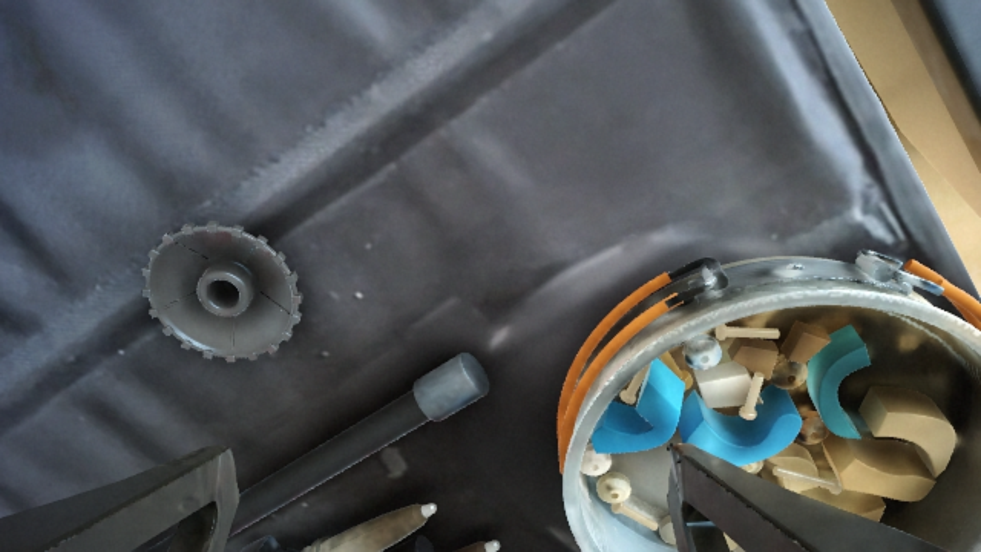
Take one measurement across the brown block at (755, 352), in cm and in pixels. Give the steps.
True size ≈ 1.7 cm
Edges: (733, 340), (775, 363)
Size in the image = √((775 - 733)² + (363 - 340)²) = 48 px
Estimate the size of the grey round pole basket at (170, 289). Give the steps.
True size ≈ 5.2 cm
Edges: (150, 258), (294, 324)
Size in the image = √((294 - 150)² + (324 - 258)²) = 158 px
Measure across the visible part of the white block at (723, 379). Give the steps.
True size ≈ 1.5 cm
Edges: (720, 364), (729, 406)
Size in the image = √((729 - 720)² + (406 - 364)²) = 43 px
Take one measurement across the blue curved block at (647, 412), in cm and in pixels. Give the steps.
True size ≈ 3.9 cm
Edges: (606, 453), (681, 380)
Size in the image = √((681 - 606)² + (453 - 380)²) = 105 px
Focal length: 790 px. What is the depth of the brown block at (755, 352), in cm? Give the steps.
Distance from the camera = focal length × true size / size in the image = 790 × 1.7 / 48 = 28.0 cm
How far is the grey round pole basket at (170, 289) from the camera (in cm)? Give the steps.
Distance from the camera = focal length × true size / size in the image = 790 × 5.2 / 158 = 26.0 cm
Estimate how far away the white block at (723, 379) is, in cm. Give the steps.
Distance from the camera = focal length × true size / size in the image = 790 × 1.5 / 43 = 27.6 cm
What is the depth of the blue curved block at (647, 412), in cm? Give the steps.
Distance from the camera = focal length × true size / size in the image = 790 × 3.9 / 105 = 29.3 cm
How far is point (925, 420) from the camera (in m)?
0.281
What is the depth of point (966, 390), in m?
0.292
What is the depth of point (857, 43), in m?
0.667
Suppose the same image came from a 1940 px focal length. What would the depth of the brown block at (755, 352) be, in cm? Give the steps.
Distance from the camera = focal length × true size / size in the image = 1940 × 1.7 / 48 = 68.7 cm
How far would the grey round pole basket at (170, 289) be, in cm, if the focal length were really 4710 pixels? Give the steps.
Distance from the camera = focal length × true size / size in the image = 4710 × 5.2 / 158 = 155.0 cm
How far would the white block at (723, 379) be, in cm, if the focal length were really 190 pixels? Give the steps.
Distance from the camera = focal length × true size / size in the image = 190 × 1.5 / 43 = 6.6 cm
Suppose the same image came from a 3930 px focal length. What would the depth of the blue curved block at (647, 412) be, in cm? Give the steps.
Distance from the camera = focal length × true size / size in the image = 3930 × 3.9 / 105 = 146.0 cm
